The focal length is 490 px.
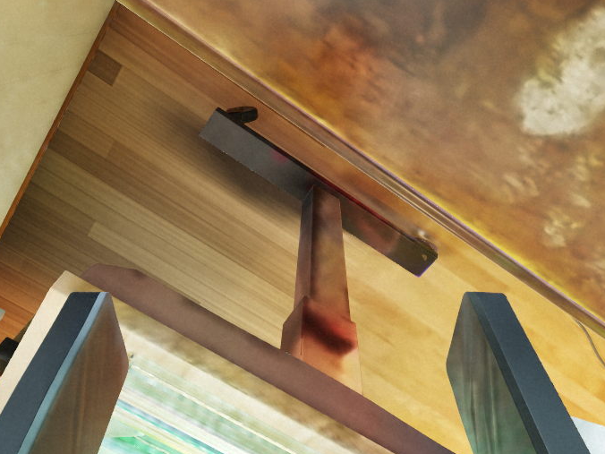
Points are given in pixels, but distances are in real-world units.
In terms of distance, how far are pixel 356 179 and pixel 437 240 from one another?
0.269 meters

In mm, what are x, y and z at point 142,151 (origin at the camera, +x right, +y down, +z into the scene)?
(-392, -184, 1206)

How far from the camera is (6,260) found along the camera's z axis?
4.469 ft

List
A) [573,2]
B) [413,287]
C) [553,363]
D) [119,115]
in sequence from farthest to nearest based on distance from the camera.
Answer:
1. [553,363]
2. [413,287]
3. [119,115]
4. [573,2]

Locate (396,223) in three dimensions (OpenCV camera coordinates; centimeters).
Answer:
(24.0, -0.9, 126.1)

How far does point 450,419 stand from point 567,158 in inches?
56.52

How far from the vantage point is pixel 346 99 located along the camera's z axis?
0.292m

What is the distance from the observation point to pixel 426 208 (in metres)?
0.323

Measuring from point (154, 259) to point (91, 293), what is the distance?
4.291ft

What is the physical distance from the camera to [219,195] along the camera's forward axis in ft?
4.096

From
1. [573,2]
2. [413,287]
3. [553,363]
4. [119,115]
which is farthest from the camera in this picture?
[553,363]

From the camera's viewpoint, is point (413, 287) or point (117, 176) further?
point (413, 287)

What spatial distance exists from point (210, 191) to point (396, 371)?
76.4cm

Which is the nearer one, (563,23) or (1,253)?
(563,23)

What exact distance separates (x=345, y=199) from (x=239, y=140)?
0.874 ft

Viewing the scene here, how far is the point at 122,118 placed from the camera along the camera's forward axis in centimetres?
117.2

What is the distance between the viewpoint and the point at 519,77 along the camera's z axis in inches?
11.11

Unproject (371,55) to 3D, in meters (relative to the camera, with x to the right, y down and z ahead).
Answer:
(0.039, -0.097, 0.280)

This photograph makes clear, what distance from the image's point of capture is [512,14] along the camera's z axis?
26.8 cm

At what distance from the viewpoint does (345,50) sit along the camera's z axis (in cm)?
28.0

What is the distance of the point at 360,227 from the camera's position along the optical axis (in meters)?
1.130

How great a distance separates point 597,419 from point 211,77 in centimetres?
149.7

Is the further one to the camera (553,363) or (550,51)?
(553,363)
